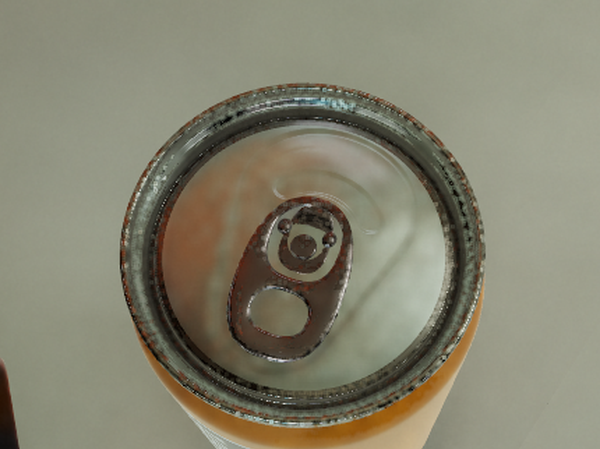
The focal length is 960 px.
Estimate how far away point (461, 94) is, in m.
0.264
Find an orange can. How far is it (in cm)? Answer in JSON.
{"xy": [349, 343], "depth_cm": 13.9}
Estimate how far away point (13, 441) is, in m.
0.116
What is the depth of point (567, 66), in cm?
26.7
